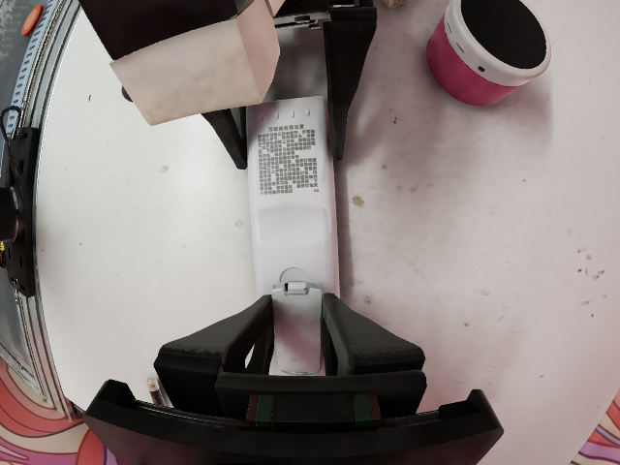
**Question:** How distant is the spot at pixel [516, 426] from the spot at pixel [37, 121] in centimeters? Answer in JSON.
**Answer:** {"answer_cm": 59.2}

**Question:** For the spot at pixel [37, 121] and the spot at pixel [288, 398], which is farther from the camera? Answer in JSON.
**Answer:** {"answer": "spot at pixel [37, 121]"}

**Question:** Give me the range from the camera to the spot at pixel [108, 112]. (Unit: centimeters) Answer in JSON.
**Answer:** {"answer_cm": 18.2}

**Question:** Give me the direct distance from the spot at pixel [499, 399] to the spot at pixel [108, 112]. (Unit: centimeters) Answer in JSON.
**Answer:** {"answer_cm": 40.7}

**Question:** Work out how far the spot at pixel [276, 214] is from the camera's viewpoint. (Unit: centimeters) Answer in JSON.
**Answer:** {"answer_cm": 15.7}

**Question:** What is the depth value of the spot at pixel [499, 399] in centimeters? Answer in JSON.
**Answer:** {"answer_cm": 17.4}

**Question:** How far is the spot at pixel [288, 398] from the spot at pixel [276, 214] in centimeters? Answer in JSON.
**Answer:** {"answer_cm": 11.2}

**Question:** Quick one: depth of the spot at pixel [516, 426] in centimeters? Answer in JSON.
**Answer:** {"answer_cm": 17.5}

